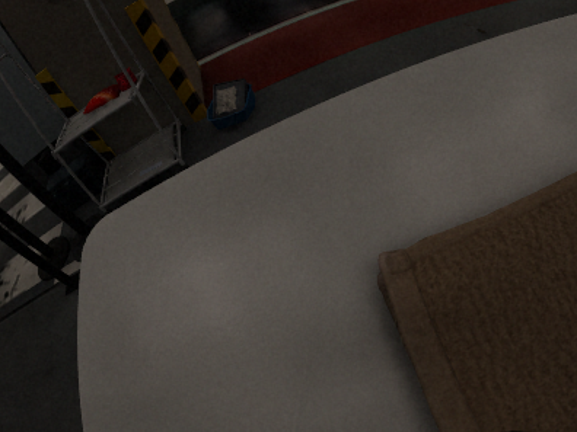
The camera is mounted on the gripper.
The rack near (142, 168) is at a depth of 1.723 metres.
In this photo, of the long brown towel near (480, 335) and the blue bin near (245, 115), the one closer to the camera is the long brown towel.
For the point at (420, 147) versus the point at (226, 130), closer to the camera is the point at (420, 147).
The distance between the lens and the point at (402, 134) is 0.262 metres.
